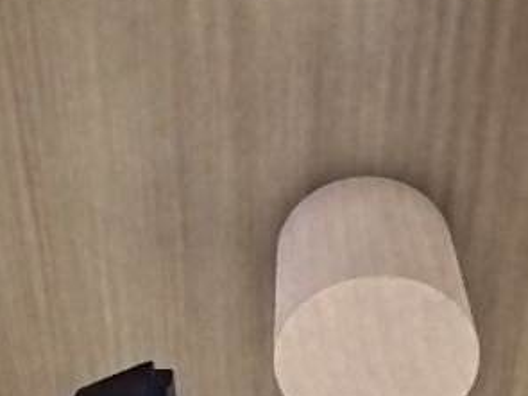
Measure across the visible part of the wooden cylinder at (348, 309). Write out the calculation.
Real size ≈ 2.7 cm
Opposite edges: (276, 309), (470, 309)
Size in the image = 470 - 276 = 194 px
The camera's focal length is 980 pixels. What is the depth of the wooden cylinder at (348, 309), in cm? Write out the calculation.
Distance = focal length · real size / size in the image = 980 · 2.7 / 194 = 13.6 cm
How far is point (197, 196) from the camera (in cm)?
16.1
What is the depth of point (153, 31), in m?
0.147
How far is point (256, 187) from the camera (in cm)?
16.0
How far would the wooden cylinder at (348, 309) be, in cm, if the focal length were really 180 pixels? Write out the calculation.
Distance = focal length · real size / size in the image = 180 · 2.7 / 194 = 2.5 cm
